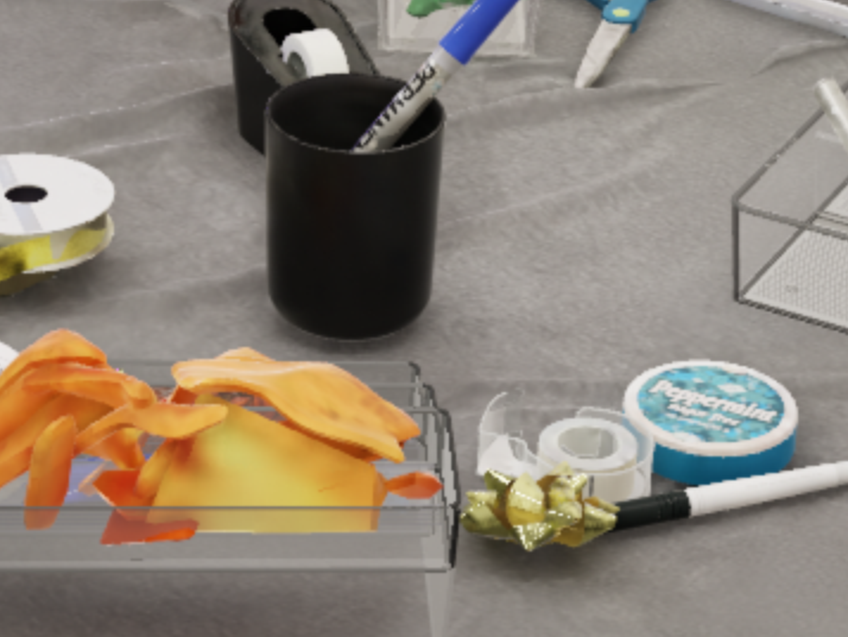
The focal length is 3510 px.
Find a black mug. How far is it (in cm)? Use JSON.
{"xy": [347, 217], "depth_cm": 159.7}
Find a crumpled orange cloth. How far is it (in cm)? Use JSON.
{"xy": [17, 431], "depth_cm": 135.8}
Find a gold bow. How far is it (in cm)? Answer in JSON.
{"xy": [535, 505], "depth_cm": 147.4}
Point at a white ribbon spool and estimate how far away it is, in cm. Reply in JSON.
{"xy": [65, 203], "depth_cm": 165.4}
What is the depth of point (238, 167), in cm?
178.6
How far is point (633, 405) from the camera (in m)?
1.566
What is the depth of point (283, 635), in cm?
142.8
